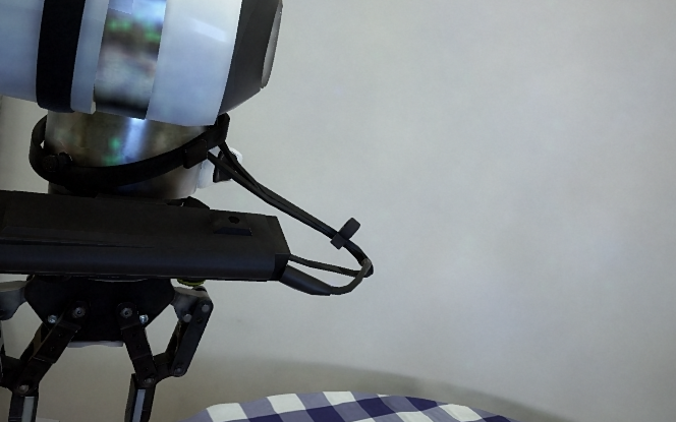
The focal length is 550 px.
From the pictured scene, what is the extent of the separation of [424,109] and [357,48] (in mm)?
139

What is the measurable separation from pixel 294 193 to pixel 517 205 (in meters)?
0.365

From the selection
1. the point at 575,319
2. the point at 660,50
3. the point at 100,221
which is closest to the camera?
the point at 100,221

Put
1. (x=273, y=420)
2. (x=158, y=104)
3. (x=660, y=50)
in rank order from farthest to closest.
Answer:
(x=660, y=50), (x=273, y=420), (x=158, y=104)

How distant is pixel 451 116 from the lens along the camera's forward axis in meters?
0.861

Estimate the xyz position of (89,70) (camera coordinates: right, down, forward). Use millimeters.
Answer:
(-91, -52, 213)

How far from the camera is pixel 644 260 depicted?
89.8 cm

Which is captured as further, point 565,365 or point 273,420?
point 565,365

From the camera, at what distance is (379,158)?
876 millimetres

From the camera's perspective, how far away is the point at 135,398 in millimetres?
383

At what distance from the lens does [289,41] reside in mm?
846

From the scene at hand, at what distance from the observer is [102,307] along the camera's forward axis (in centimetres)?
35.7

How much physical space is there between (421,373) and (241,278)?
727mm

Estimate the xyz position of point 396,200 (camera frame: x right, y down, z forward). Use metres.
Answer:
(0.097, -0.017, 0.889)

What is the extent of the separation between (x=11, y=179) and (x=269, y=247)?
764 millimetres

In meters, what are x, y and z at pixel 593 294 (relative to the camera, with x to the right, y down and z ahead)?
(0.440, 0.144, 0.912)

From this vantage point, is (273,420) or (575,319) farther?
(575,319)

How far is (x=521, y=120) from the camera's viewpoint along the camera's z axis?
0.859 m

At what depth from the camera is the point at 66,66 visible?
0.683 ft

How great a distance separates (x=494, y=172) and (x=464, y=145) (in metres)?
0.066

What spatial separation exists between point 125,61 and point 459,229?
743mm

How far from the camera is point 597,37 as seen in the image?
32.69 inches

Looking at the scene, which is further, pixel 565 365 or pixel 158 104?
pixel 565 365
